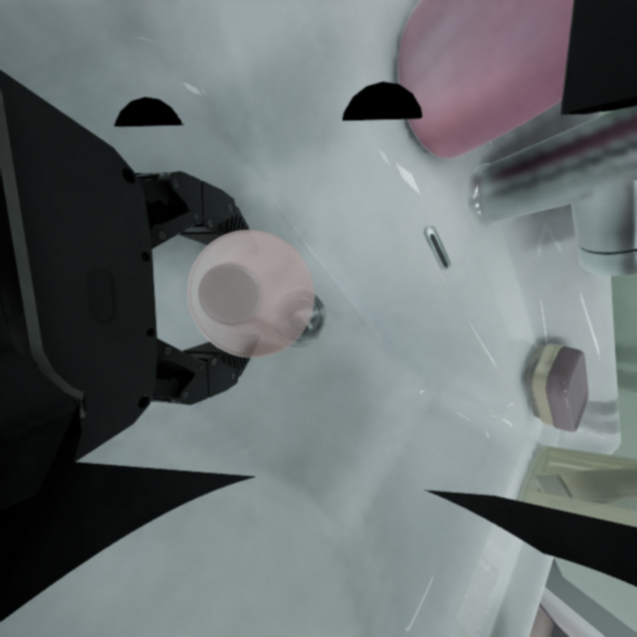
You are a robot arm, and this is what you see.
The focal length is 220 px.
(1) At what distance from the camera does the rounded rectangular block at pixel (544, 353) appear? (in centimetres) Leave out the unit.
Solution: 25.4
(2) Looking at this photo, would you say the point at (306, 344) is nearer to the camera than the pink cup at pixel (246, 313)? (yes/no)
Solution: No.
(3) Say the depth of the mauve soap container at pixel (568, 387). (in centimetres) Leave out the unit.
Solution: 22.6
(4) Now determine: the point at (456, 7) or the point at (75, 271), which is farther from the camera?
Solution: point at (456, 7)
